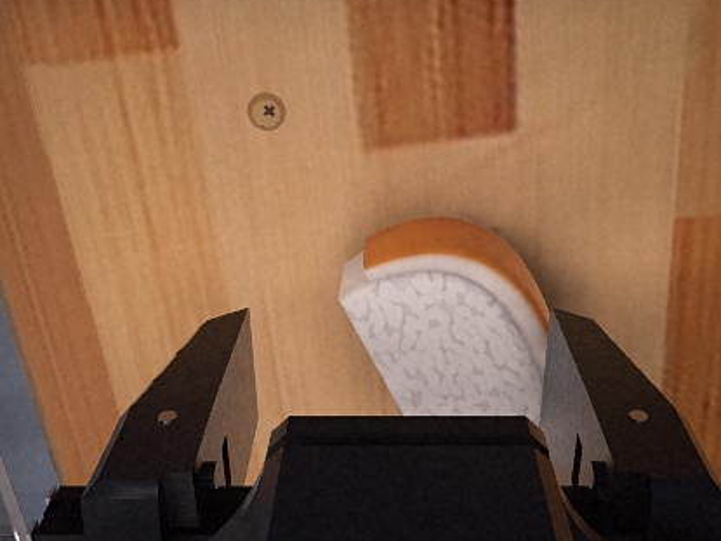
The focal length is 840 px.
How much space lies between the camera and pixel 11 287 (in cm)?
18.9

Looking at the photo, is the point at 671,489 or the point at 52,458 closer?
the point at 671,489

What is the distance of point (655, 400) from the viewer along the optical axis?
0.12 m

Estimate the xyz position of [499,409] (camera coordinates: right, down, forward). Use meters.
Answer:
(0.029, 0.029, 0.175)

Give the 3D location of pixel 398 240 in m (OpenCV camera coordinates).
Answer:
(0.008, -0.006, 0.167)

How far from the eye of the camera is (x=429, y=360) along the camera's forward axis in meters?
0.17

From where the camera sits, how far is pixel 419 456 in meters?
0.08

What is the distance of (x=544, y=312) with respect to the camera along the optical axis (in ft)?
0.55

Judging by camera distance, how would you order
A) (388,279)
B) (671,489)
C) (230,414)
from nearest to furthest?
(671,489)
(230,414)
(388,279)

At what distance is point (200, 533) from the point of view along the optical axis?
0.12 metres

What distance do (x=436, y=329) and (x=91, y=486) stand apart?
0.254 feet

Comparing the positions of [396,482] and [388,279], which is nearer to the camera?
[396,482]

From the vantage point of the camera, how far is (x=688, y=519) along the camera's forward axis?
108 mm

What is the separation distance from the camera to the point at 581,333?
145 millimetres

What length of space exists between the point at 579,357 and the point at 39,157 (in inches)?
4.55

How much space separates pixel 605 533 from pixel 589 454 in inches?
0.58

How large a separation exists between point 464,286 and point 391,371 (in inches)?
0.96

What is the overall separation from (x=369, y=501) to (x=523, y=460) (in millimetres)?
16

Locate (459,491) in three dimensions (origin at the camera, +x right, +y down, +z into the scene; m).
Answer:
(0.009, 0.020, 0.076)

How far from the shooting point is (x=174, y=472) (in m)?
0.11

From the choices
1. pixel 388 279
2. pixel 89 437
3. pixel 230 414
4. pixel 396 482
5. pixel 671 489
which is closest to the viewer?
pixel 396 482

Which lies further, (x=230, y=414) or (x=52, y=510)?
(x=230, y=414)

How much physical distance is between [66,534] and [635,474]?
3.02 inches
